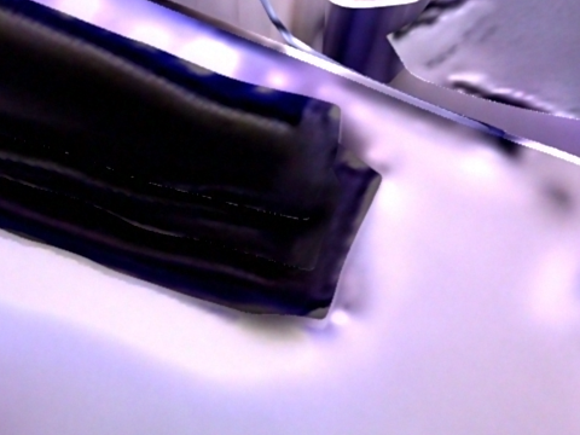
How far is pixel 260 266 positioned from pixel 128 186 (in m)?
0.109

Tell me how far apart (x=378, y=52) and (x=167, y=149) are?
11.35 inches

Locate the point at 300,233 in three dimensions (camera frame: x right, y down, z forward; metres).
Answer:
(0.007, 0.011, 0.930)

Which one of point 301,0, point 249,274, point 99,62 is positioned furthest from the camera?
point 301,0

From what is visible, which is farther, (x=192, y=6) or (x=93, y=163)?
(x=192, y=6)

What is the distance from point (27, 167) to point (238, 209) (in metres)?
0.153

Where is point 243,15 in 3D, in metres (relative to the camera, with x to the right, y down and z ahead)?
(-0.038, -0.166, 1.112)

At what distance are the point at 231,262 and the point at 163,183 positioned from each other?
7.3 centimetres

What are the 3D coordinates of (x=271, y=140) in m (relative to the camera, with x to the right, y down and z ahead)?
(-0.013, -0.055, 0.966)

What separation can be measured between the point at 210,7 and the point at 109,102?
0.168 m

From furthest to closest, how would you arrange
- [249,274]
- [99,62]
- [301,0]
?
[301,0], [99,62], [249,274]

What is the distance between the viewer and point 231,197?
36.80 inches

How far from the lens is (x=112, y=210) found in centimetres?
93.6

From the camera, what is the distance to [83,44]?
1.014 metres

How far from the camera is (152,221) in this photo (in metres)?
0.932

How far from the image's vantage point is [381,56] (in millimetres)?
1174

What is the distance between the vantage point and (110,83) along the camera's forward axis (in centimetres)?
99.1

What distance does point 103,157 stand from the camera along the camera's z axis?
94.7cm

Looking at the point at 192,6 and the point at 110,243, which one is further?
the point at 192,6

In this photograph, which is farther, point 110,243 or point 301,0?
point 301,0

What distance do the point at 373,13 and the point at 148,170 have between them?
0.280m

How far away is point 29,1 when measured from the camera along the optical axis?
1.032 meters

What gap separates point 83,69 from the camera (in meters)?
0.999
